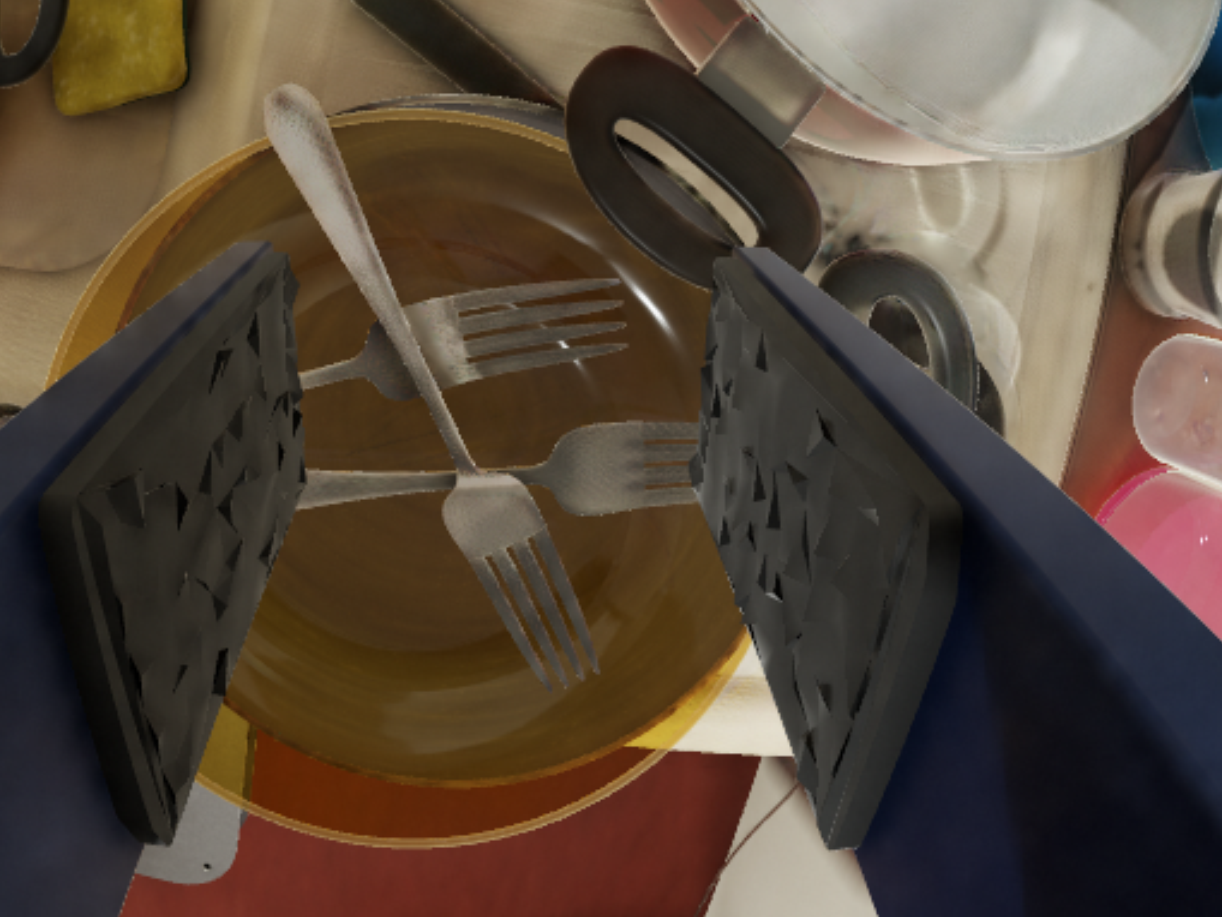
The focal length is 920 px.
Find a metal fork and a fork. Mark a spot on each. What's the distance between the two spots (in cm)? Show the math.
Metal fork: at (579, 478), depth ≈ 25.7 cm
Fork: at (325, 183), depth ≈ 23.6 cm
Difference across the image ≈ 10.5 cm
Depth difference = 25.7 - 23.6 = 2.1 cm
Straight-line distance = √(difference across the image² + depth difference²) = √(10.5² + 2.1²) = 10.7 cm
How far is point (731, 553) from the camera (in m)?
0.078
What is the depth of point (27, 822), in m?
0.036
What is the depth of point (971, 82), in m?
0.341
